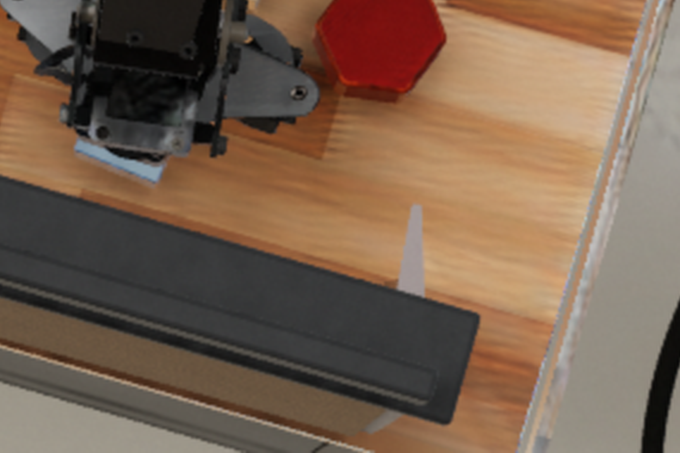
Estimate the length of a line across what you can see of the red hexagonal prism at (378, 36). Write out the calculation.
Real size ≈ 3.8 cm
Opposite edges: (331, 0), (425, 71)
Size in the image = √((425 - 331)² + (71 - 0)²) = 118 px
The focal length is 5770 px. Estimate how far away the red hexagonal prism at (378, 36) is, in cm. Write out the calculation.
Distance from the camera = focal length × real size / size in the image = 5770 × 3.8 / 118 = 185.8 cm
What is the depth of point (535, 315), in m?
1.90
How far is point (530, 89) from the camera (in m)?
1.90
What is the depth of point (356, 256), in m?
1.90
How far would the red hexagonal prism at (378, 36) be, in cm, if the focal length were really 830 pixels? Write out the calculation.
Distance from the camera = focal length × real size / size in the image = 830 × 3.8 / 118 = 26.7 cm
